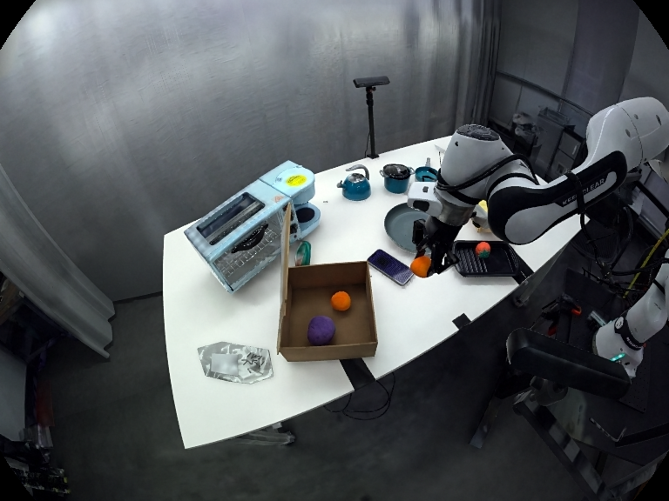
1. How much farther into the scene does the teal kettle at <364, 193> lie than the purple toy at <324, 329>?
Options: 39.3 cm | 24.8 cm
39.3 cm
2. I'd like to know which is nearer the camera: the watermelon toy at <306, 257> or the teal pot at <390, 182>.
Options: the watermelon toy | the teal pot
the watermelon toy
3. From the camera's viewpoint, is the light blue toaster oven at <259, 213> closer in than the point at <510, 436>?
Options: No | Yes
Yes
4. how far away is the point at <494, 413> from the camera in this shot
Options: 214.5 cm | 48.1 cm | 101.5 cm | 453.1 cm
101.5 cm
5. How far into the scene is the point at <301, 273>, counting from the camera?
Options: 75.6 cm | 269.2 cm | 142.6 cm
75.6 cm
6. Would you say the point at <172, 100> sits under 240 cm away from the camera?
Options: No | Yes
Yes
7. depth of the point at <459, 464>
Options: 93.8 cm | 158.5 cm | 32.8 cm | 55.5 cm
93.8 cm
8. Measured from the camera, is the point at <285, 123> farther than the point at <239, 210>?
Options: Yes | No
Yes
